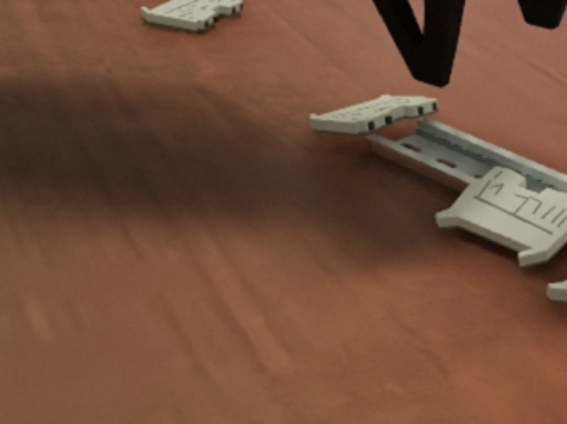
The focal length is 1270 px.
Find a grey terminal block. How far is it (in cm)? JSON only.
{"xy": [353, 117], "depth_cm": 51.2}
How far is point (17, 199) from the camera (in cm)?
45.6
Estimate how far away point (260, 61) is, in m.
0.604
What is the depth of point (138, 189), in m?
0.471
